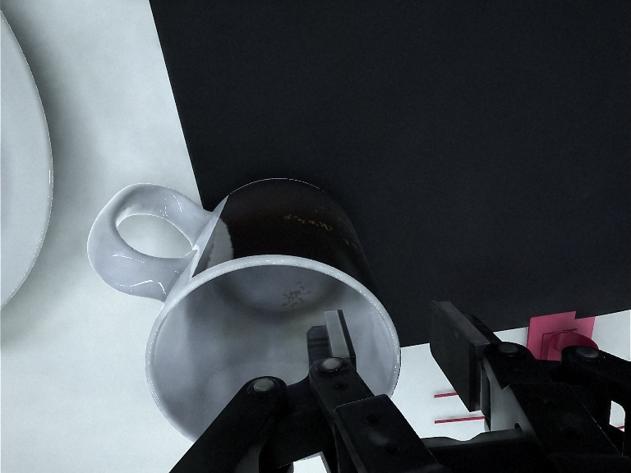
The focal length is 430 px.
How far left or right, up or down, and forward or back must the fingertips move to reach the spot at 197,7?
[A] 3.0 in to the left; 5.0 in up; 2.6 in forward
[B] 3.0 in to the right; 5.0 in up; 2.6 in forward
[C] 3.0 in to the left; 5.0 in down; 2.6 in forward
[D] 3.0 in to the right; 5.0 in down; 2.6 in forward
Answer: A
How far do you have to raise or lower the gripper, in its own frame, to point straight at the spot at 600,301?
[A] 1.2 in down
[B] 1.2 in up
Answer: A
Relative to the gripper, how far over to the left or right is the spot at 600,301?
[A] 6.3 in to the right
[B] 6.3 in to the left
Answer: A
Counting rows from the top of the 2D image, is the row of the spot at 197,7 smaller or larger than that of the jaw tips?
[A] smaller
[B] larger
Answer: A
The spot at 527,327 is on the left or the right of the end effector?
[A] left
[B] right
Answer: B
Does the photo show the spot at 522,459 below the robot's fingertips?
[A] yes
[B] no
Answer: A
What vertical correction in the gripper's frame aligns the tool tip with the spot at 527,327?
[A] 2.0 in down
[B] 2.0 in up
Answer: A
